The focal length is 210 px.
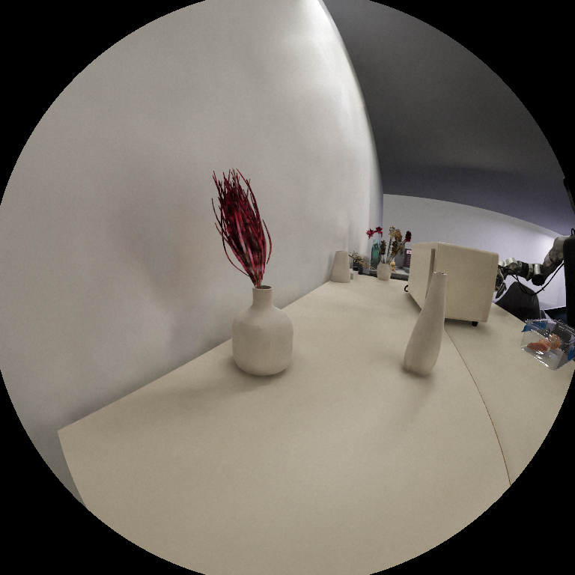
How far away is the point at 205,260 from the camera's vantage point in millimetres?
275

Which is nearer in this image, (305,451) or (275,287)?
(305,451)

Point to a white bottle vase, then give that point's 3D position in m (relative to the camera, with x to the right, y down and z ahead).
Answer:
(261, 326), at (-0.027, 0.041, 0.212)

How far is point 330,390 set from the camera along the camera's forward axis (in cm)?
20.2

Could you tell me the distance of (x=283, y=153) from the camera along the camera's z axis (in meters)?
0.40

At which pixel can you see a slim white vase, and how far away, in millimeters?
(421, 356), 207 millimeters

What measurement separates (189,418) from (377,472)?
6.46 inches

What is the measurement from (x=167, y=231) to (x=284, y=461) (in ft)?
0.85

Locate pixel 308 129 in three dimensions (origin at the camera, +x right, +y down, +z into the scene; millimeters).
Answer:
(65, -479, 497)

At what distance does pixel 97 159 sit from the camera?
110 mm

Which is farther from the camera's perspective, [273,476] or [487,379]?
[487,379]

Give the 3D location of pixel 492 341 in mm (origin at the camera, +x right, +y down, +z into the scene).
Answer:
(433, 113, 271)

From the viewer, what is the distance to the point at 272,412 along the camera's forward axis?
16.9cm

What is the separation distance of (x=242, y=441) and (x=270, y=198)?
1.323 ft

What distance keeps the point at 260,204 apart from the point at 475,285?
50.4 centimetres

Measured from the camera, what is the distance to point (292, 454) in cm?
12.3

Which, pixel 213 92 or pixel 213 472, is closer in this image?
pixel 213 472

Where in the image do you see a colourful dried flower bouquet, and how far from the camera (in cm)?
[394, 234], 78.2 cm

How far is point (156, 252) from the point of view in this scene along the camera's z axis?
0.20 metres

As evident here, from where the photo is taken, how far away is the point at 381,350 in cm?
28.6
